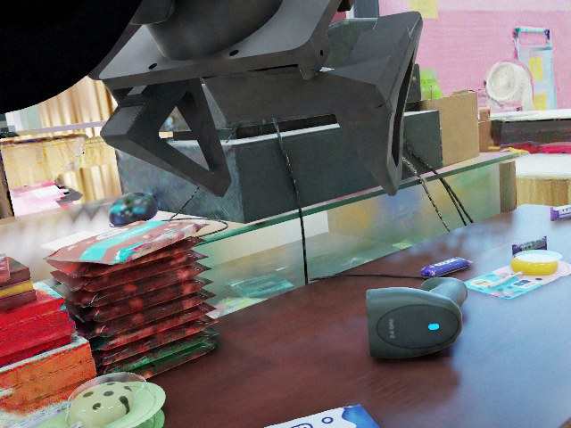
how far between the dark grey barcode scanner at (438, 300) and the small white fan at (499, 90)
Measure in centimetres. Tell me briefly. It's about 177.0 centimeters.
Can you tell how far the red box at (53, 343) is from the camera (centimetres)? Tell me briefly. Around 48.6 centimeters.
How far off is the surface at (179, 240) from the red box at (53, 343) (centimetres)? Tell me briefly. Around 14.5 centimeters, point to point.
I want the one farther from the camera, the dark grey barcode scanner at (438, 300) or the small white fan at (499, 90). Tell me briefly. I think the small white fan.
How much farther than the surface at (179, 240) is the surface at (492, 277) from the camera (centimetres)? Tell me briefly. That's about 16.8 centimeters.
How far off is the surface at (191, 162) from the surface at (83, 345) (centimetres)? Tell me briefly. Around 27.4 centimeters, point to point.
